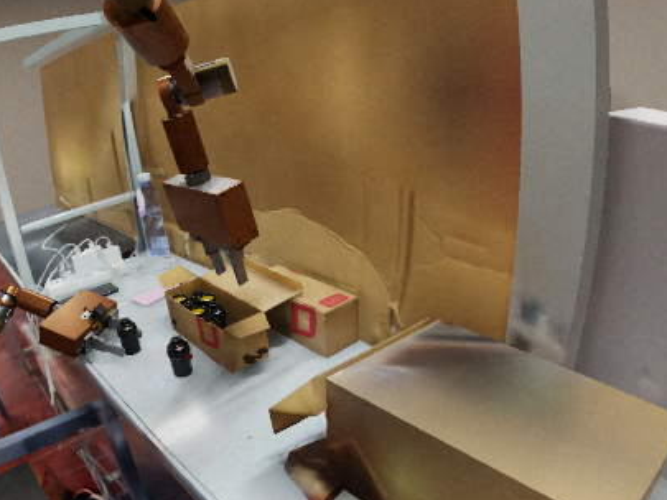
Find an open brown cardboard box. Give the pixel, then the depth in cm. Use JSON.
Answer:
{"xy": [218, 346], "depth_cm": 80.3}

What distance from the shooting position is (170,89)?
0.604 m

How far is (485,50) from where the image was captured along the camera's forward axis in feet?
1.898

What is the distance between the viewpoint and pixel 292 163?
37.40 inches

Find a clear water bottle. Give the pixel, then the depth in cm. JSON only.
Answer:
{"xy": [150, 201], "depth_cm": 126.6}

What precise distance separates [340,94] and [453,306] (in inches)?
14.83

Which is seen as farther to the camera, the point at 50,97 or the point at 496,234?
the point at 50,97

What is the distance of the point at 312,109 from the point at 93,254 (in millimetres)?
700

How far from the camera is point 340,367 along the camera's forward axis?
0.551 metres

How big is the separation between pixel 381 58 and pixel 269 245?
484mm

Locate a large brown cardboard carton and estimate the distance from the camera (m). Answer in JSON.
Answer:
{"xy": [424, 415], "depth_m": 0.463}

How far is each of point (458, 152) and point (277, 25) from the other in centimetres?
43.2

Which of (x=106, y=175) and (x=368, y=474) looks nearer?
(x=368, y=474)

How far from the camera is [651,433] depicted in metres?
0.411

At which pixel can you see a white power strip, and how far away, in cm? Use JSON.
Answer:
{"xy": [69, 280], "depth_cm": 113.9}

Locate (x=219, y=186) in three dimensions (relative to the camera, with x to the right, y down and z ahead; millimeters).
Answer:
(-146, -84, 649)

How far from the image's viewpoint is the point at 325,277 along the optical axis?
37.00 inches

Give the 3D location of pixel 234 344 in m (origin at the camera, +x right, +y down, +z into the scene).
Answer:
(-0.157, 0.151, 0.790)

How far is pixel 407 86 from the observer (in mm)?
693

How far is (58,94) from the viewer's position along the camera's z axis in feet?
5.632

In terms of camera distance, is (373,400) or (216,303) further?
(216,303)
